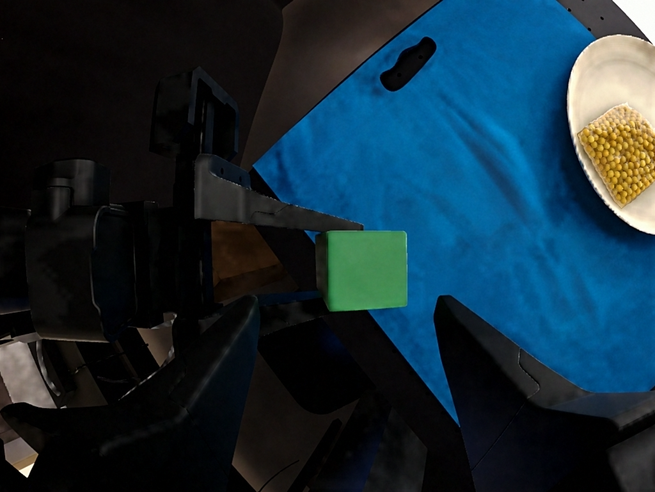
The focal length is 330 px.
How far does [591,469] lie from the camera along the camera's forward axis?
0.035m

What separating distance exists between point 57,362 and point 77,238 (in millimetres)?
787

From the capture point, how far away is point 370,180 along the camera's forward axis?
0.305 m

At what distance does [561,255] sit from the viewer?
25.1cm

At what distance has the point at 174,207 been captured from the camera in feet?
0.467

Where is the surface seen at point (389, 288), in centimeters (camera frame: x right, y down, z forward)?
(2.2, 1.5, 11.5)

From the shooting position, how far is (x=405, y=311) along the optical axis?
0.302 meters

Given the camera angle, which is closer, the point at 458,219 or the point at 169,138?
the point at 169,138

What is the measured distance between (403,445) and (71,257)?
2.120 ft

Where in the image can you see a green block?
[376,259]

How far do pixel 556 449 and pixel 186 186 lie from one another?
16.9 centimetres

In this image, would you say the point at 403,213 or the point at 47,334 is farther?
the point at 403,213

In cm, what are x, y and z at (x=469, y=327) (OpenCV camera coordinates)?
(3.9, 2.2, 8.2)

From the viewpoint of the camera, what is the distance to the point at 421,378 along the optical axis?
1.007 feet

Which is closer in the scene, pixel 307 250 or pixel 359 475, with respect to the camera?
pixel 307 250

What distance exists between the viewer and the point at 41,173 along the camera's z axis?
0.089m

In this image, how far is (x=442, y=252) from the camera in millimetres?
290

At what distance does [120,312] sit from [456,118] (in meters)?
0.298
